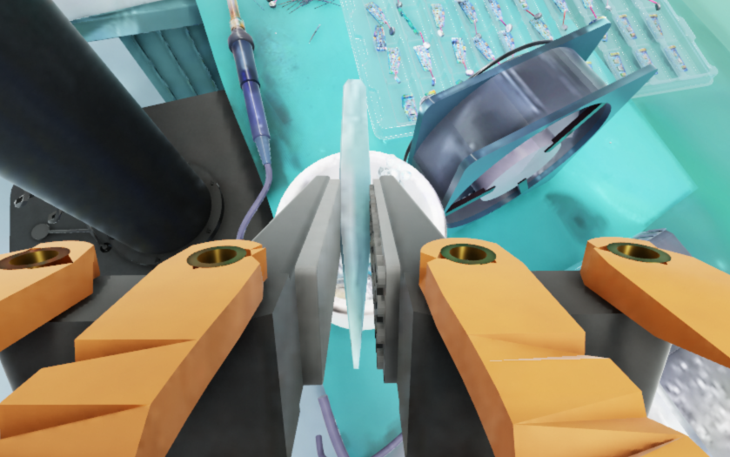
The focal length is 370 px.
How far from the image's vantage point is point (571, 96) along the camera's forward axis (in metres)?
0.17

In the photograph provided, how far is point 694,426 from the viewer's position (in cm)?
14.8

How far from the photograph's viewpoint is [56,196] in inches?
16.26

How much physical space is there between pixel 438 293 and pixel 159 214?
1.851 feet

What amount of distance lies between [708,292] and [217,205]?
2.203ft

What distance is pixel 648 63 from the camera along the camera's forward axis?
12.87 inches

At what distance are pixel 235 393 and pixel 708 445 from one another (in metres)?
0.20

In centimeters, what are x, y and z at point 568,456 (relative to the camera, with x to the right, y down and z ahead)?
(1.0, 1.2, 1.8)

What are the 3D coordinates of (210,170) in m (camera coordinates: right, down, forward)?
(-0.275, -0.104, 0.680)

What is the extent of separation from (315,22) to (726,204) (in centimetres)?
37.3

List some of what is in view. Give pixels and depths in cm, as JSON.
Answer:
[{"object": "tweezers", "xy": [351, 237], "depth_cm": 10.7}, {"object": "purple-grey cord", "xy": [248, 217], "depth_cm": 27.5}, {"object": "dark soldering iron", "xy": [244, 48], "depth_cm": 31.1}, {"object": "dark fume extractor fan", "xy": [480, 130], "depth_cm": 17.7}]

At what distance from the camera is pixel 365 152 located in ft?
0.40

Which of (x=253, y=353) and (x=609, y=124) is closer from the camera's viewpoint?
(x=253, y=353)

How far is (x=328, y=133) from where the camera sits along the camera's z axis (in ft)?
0.99

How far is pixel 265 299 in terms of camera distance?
0.04 m

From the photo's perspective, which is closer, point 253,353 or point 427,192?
point 253,353

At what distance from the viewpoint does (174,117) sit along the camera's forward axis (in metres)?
0.72

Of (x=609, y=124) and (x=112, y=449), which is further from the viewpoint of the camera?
(x=609, y=124)
